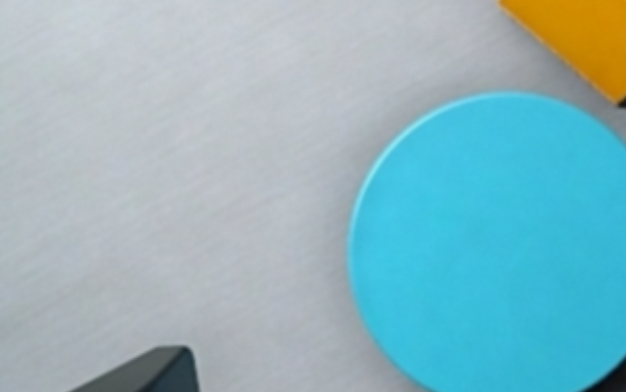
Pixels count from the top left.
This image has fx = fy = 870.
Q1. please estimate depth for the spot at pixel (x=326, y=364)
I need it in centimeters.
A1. 15.4 centimeters

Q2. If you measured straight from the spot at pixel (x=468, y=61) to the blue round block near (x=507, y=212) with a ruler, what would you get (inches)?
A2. 1.2 inches

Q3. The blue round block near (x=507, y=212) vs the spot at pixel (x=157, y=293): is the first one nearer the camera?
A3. Yes

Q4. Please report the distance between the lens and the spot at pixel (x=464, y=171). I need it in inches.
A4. 5.4 inches

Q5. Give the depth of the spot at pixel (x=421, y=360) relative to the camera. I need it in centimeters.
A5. 13.7 centimeters

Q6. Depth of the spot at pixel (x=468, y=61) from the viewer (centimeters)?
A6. 15.1 centimeters

